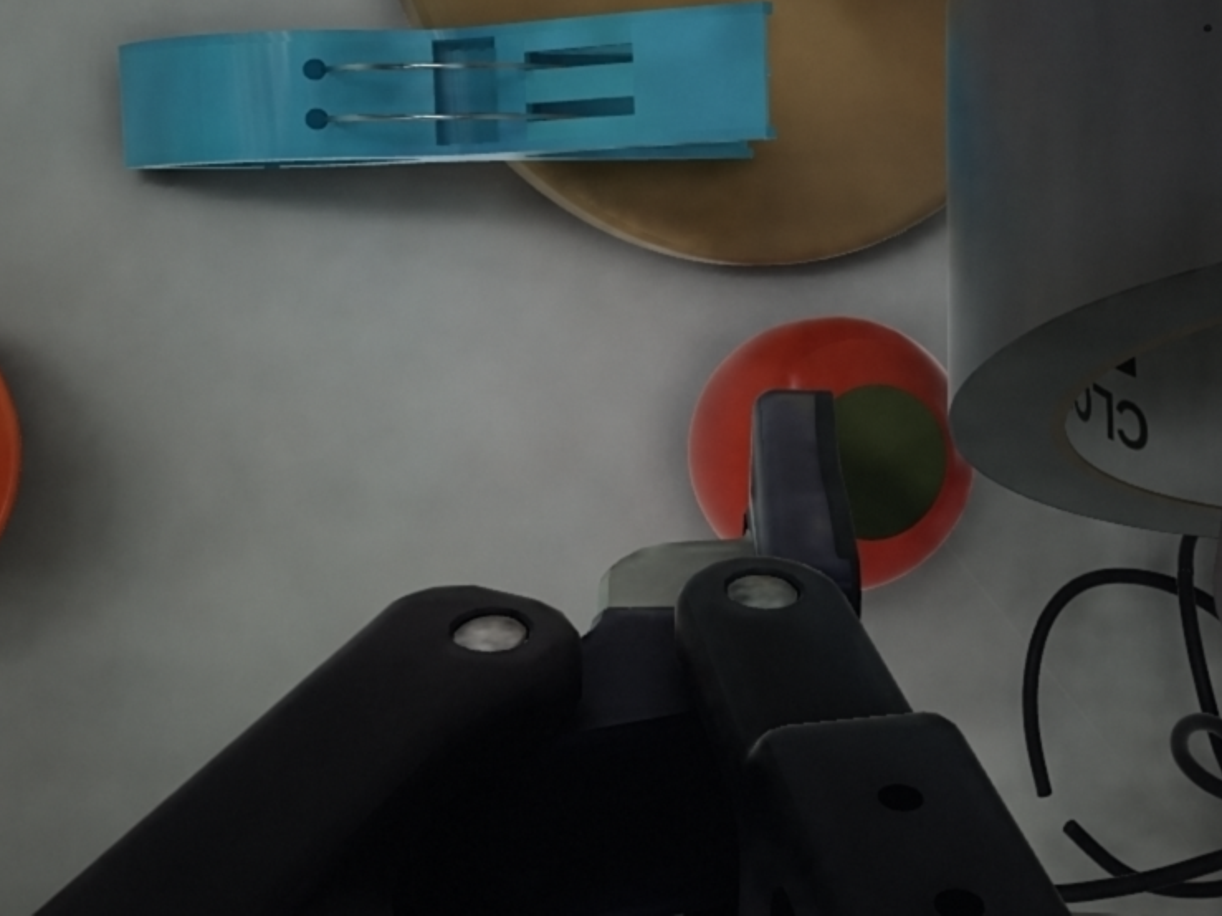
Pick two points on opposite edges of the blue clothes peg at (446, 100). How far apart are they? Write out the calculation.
Real size ≈ 2.5 cm
Opposite edges: (444, 29), (448, 161)
Size in pixels = √((448 - 444)² + (161 - 29)²) = 132 px
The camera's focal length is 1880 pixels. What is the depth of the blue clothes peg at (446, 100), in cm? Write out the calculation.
Distance from the camera = focal length · real size / size in pixels = 1880 · 2.5 / 132 = 35.6 cm
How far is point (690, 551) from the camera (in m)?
0.14
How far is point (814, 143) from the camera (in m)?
0.39
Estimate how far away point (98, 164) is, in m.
0.35
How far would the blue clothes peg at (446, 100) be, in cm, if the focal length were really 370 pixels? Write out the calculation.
Distance from the camera = focal length · real size / size in pixels = 370 · 2.5 / 132 = 7.0 cm
